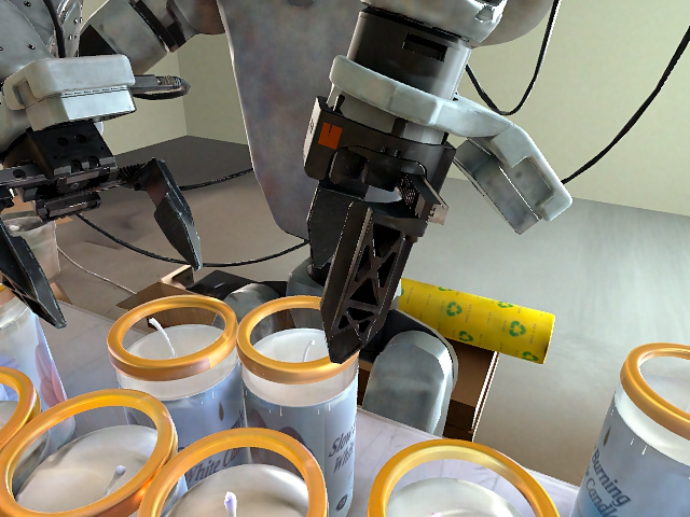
[INFO] the spot at pixel 170,14 vs the spot at pixel 373,147 depth delta: 27 cm
[INFO] additional distance the spot at pixel 130,23 beyond the spot at pixel 344,359: 23 cm
[INFO] closer to camera (the spot at pixel 253,10 vs the spot at pixel 92,95): the spot at pixel 92,95
[INFO] depth to the spot at pixel 278,287: 66 cm
